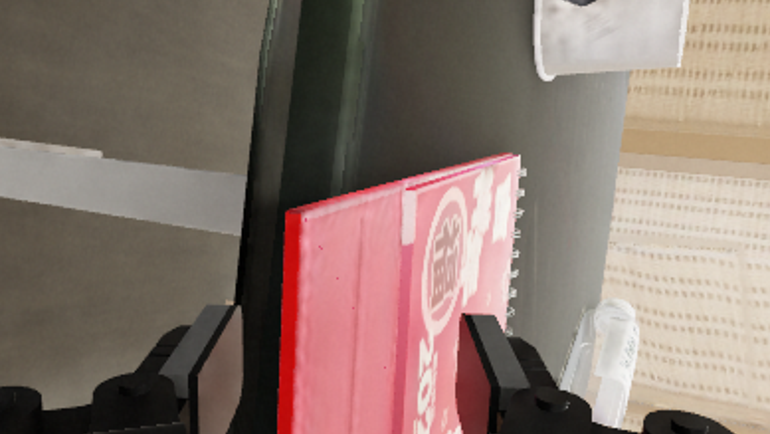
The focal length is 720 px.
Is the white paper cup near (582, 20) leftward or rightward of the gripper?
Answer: right
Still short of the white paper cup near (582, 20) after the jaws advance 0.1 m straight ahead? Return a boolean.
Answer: true
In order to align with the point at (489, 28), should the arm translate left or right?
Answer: right
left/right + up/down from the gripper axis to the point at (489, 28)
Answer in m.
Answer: 0.055 right, 0.072 up
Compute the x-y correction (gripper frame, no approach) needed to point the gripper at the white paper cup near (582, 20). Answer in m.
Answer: 0.113 right, 0.078 up
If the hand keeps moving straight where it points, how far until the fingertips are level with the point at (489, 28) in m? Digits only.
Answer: 0.183
